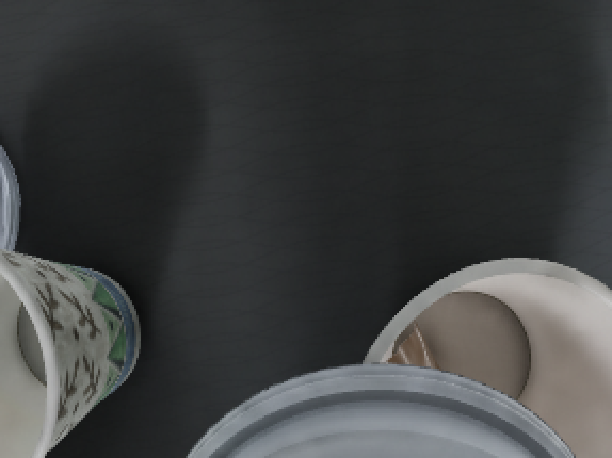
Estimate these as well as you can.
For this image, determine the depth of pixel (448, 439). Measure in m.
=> The camera is 0.10 m from pixel (448, 439).
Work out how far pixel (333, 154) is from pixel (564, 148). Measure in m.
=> About 0.10 m, straight-line.
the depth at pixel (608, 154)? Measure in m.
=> Roughly 0.27 m.
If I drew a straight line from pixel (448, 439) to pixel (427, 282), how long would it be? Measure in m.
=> It's about 0.18 m.
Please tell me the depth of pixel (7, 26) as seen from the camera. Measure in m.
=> Looks like 0.31 m.
